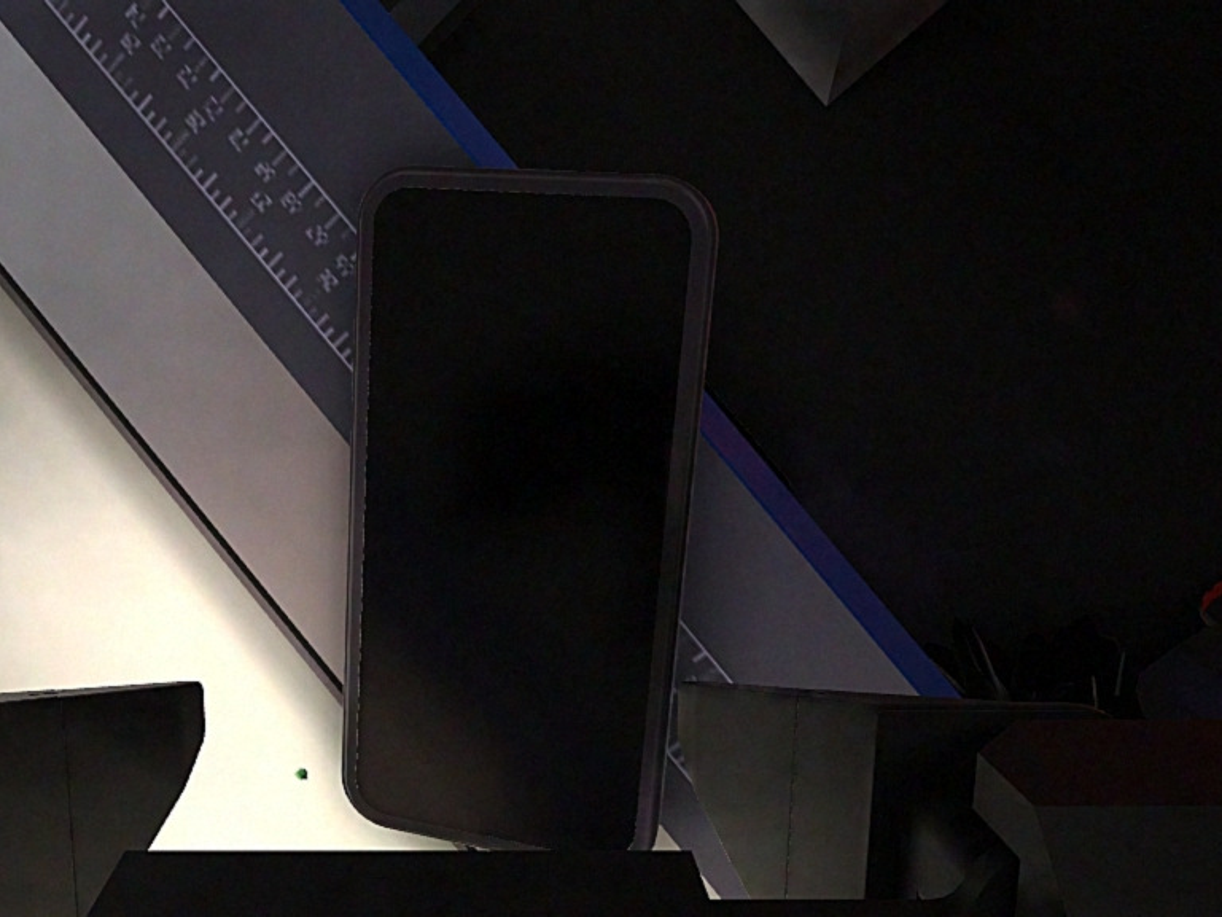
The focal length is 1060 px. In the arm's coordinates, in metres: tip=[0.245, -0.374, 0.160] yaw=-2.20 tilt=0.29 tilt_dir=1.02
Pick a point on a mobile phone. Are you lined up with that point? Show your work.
Mobile phone: pixel (503, 608)
Spot straight below the gripper: (522, 596)
Gap right in the picture ≈ -0.004 m
Gap up in the picture ≈ -0.004 m
Picture right, in the arm's axes = (cos(yaw), sin(yaw)) = (cos(-2.20), sin(-2.20)) = (-0.589, -0.808)
Picture up, in the arm's axes = (-sin(yaw), cos(yaw)) = (0.808, -0.589)
Move = gap right × picture right + gap up × picture up = -0.004 × (-0.589, -0.808) + (-0.004) × (0.808, -0.589) = (-0.001, 0.006) m
New position = tip + move = (0.245, -0.374) + (-0.001, 0.006) = (0.244, -0.368) m
Distance to move = √((-0.001)² + 0.006²) = 0.006 m
Lined up (within 0.02 m)? 0.006 < 0.02, so yes
